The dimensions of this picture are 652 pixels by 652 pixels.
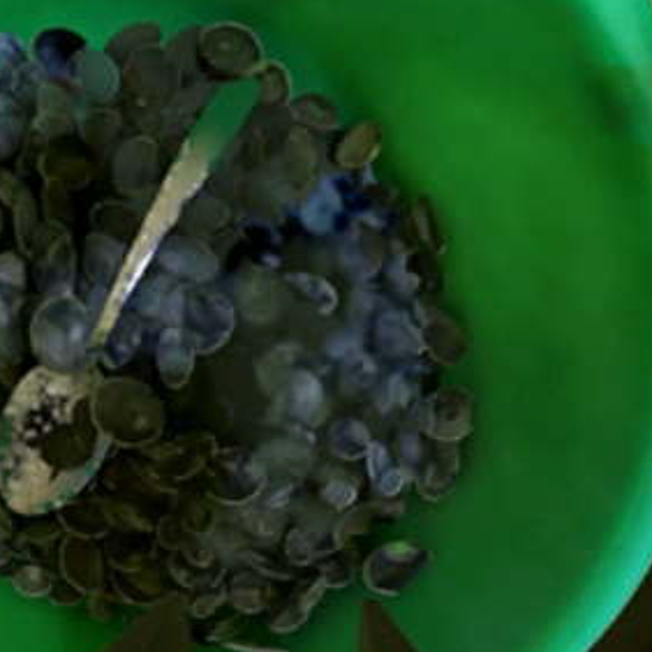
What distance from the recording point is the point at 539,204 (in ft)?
0.487

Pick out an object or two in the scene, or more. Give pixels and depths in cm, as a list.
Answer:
- metal spoon (19, 489): 17.6 cm
- dark disc (225, 468): 20.1 cm

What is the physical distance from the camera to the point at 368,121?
202mm

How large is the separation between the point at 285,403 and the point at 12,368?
10.0 cm

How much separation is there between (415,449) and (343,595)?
0.231 feet

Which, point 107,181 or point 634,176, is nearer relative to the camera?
point 634,176

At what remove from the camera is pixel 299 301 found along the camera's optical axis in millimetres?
206

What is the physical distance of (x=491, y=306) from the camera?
18.9 cm

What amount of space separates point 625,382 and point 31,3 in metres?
0.255

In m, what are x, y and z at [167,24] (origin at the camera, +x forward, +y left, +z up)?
(0.209, 0.066, 0.124)

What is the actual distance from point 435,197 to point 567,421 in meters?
0.092

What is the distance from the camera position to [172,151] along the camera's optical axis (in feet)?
0.626

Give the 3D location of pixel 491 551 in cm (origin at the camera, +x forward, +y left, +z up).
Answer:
(17.8, -5.5, -7.6)

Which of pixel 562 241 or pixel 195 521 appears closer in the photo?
pixel 562 241

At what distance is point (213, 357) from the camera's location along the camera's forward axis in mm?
197

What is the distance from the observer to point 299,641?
0.696 feet

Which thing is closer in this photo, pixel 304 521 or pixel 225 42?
pixel 225 42

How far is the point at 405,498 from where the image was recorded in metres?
0.226
